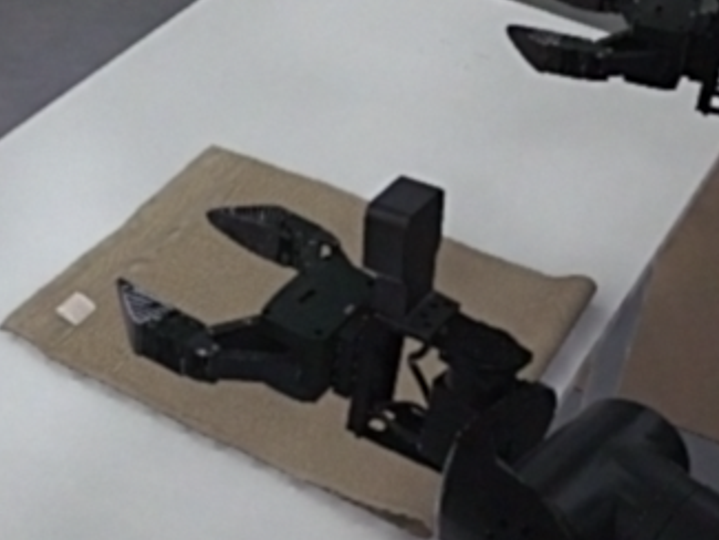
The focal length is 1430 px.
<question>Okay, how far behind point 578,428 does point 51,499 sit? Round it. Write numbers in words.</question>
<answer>Nine inches.</answer>
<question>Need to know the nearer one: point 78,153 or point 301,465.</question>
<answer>Point 301,465.</answer>
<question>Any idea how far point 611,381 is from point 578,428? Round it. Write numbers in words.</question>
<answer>Forty inches.</answer>
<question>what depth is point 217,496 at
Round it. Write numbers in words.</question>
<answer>Forty-two inches.</answer>
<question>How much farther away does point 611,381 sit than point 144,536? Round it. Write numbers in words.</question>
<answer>Thirty-one inches.</answer>
